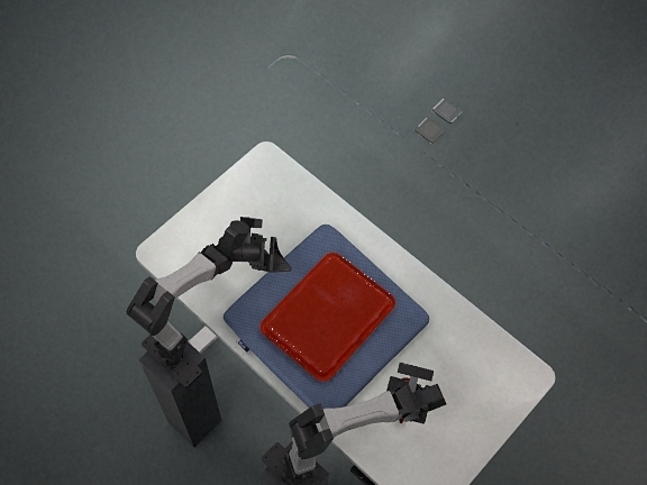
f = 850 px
distance from the red tray at x=336, y=320 to the blue mat at x=270, y=290 is roughly 22 centimetres
Comparing the red tray at x=336, y=320 with the surface at x=486, y=281, the object at greater depth is the surface at x=486, y=281.
The z-distance from the camera to the blue mat at x=270, y=290 is 254 centimetres.
The surface at x=598, y=335 sits 335 centimetres from the camera.
